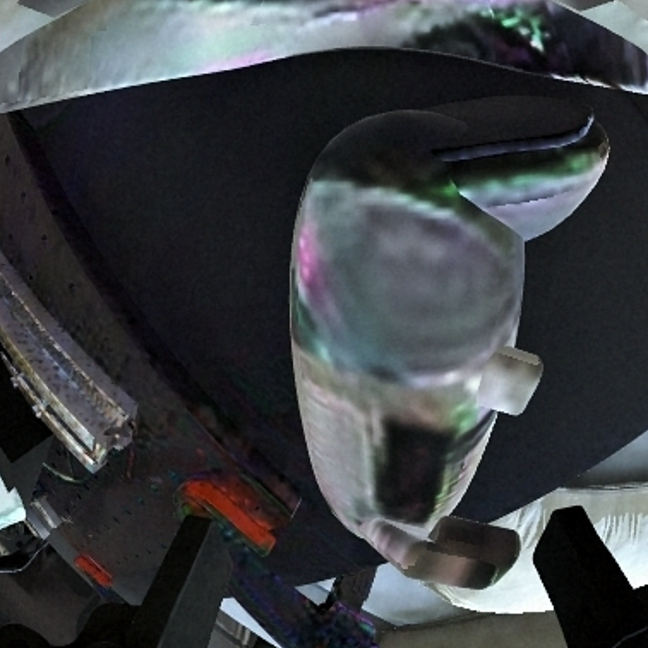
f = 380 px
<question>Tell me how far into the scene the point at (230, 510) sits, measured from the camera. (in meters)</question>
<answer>That's 0.120 m.</answer>
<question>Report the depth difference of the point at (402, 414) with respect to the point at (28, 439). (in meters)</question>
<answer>Close to -0.055 m.</answer>
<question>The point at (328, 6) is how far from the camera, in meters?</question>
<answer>Maybe 0.066 m.</answer>
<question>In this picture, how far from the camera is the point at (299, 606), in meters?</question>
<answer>Estimated at 0.119 m.</answer>
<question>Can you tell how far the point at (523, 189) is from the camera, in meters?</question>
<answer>Its depth is about 0.041 m.</answer>
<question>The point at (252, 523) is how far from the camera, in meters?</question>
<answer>Around 0.123 m.</answer>
